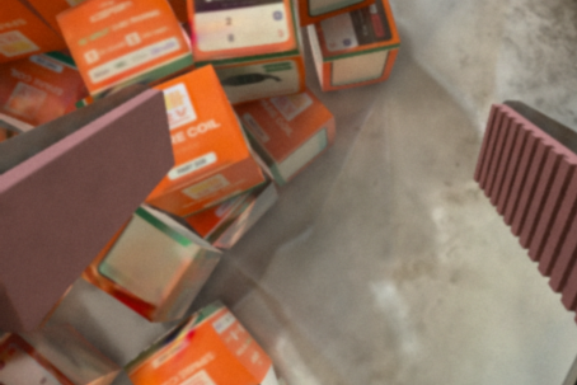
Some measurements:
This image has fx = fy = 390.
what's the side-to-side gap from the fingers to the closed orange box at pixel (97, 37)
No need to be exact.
Left: 11 cm
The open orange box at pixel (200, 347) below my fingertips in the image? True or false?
True
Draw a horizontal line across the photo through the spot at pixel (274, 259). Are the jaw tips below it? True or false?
False
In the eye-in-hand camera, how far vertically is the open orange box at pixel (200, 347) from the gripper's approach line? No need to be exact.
Down: 13 cm
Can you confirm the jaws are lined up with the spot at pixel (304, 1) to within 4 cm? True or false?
True
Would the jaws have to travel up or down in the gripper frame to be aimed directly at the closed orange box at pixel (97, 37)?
Up
